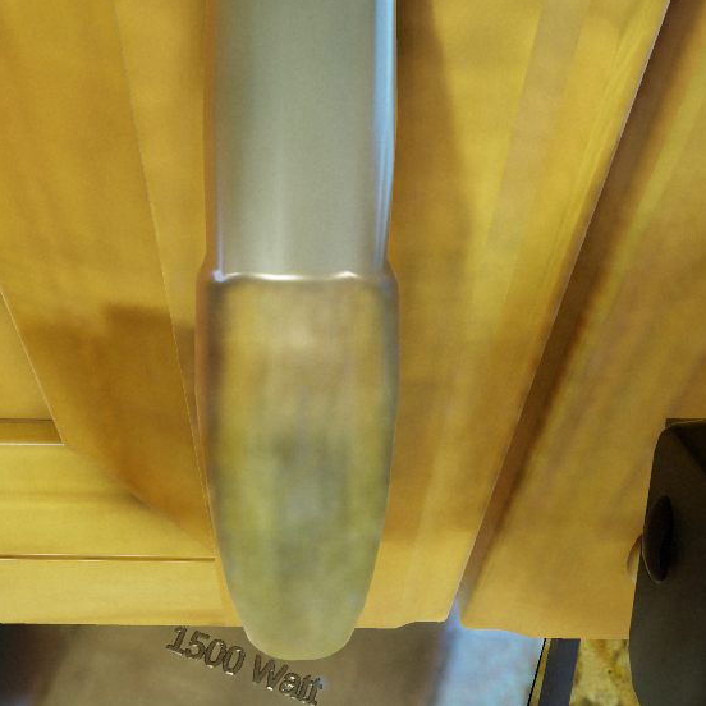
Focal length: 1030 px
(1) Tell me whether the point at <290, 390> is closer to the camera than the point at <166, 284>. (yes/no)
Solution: yes
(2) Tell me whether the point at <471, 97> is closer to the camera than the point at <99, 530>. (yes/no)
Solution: yes
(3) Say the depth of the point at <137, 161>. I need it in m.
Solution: 0.080
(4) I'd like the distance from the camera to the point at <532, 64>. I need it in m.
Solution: 0.071
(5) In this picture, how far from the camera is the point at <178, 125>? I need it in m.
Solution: 0.075
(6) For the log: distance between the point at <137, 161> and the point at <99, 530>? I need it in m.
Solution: 0.076
